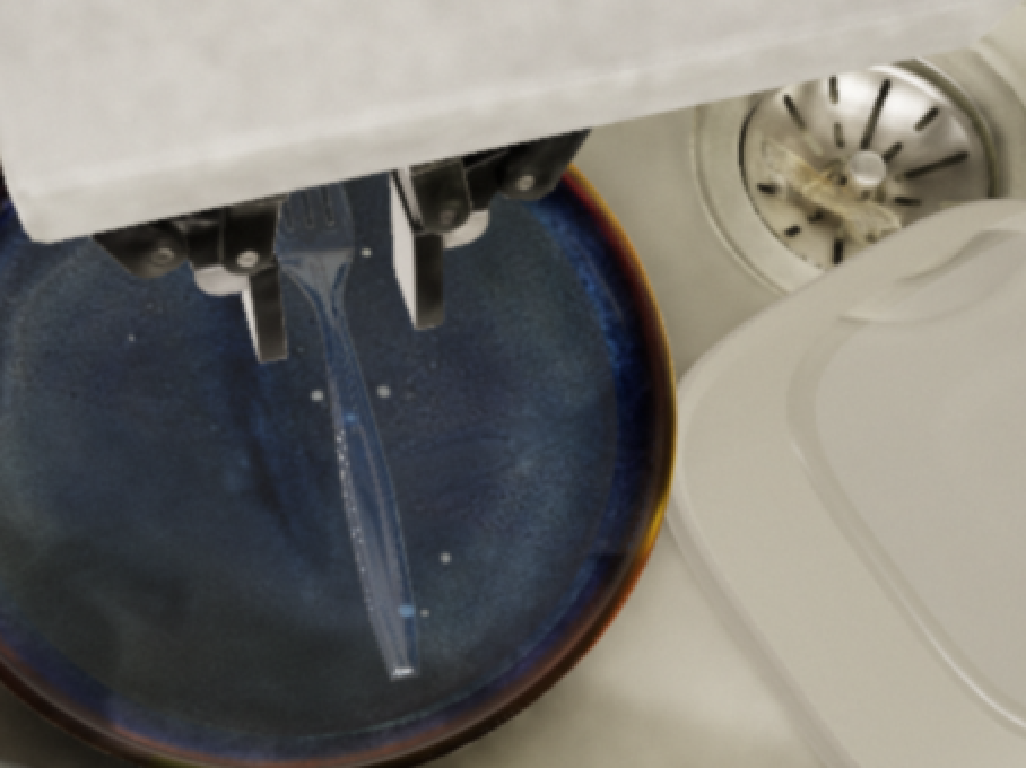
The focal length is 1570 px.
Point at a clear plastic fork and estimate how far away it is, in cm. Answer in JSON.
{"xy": [369, 538], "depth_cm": 42.9}
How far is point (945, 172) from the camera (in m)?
0.526
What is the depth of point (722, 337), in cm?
48.6
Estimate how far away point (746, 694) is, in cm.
44.7
